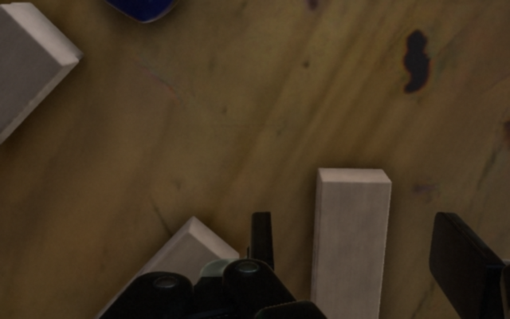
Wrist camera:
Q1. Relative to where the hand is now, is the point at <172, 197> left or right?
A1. left

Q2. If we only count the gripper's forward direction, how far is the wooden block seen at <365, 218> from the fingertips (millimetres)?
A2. 16 mm

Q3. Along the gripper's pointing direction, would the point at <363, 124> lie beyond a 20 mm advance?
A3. yes

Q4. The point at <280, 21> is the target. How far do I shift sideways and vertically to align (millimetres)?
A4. left 23 mm, up 67 mm

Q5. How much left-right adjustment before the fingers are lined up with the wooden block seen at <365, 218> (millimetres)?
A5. right 8 mm

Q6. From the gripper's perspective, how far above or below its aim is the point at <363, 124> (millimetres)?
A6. up 30 mm

